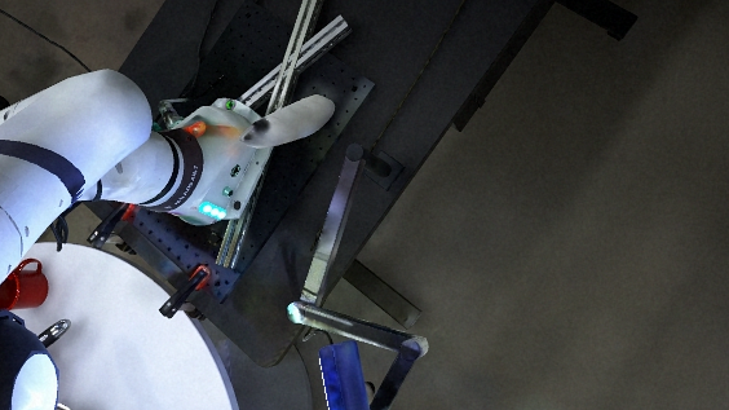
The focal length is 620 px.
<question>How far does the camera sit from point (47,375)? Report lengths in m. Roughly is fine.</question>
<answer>0.5</answer>
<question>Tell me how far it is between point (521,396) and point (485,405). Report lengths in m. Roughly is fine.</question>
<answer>0.1</answer>
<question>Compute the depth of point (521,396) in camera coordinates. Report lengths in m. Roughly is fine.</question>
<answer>1.7</answer>
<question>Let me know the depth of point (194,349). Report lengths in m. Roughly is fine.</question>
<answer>1.2</answer>
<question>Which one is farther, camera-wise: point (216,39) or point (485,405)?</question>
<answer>point (485,405)</answer>
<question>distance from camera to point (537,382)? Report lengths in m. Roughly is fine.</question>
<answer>1.7</answer>
